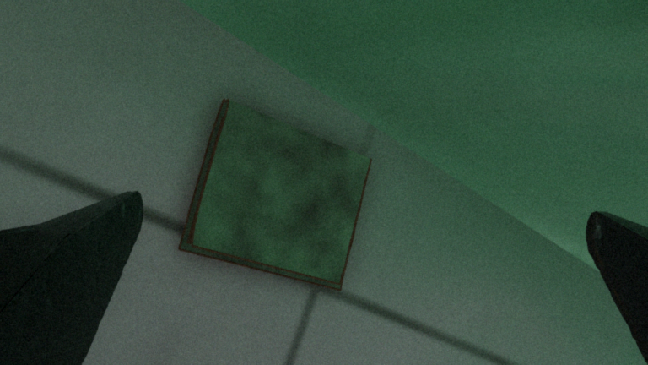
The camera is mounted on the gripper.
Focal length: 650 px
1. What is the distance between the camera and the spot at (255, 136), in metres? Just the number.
0.22
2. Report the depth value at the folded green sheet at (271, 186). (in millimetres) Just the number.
223
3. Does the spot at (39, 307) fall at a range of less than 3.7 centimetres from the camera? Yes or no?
No
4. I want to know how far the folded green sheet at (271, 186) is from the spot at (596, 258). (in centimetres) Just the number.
12
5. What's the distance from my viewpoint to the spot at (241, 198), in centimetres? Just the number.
22
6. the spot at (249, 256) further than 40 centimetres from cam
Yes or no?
No
